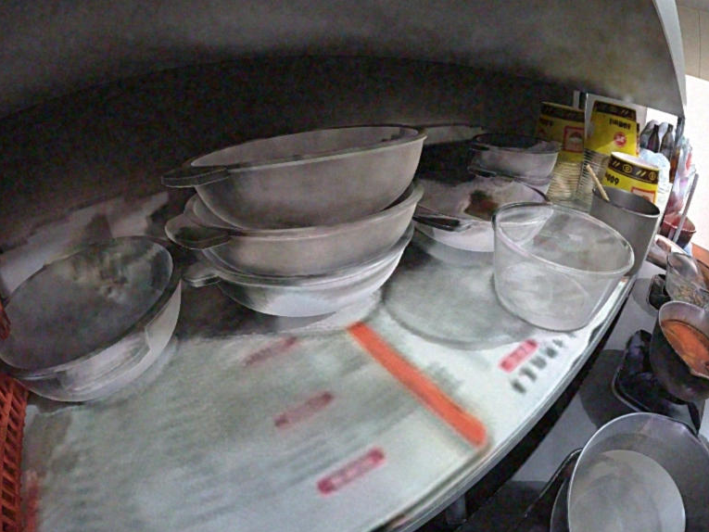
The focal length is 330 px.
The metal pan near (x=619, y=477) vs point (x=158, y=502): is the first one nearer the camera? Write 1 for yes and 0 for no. 0
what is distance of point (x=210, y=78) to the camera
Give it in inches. 12.2 inches
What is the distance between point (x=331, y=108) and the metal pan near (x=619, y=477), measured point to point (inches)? 22.7 inches
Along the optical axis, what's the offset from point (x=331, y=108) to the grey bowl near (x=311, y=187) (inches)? -9.2 inches
